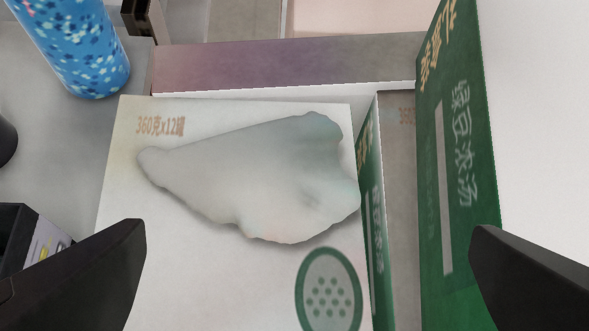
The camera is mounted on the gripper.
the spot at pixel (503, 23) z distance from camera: 24.7 centimetres.
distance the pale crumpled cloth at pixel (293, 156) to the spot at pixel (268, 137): 3.0 centimetres.
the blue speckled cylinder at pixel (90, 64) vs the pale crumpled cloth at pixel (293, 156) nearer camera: The pale crumpled cloth.
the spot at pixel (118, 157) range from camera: 34.2 centimetres.
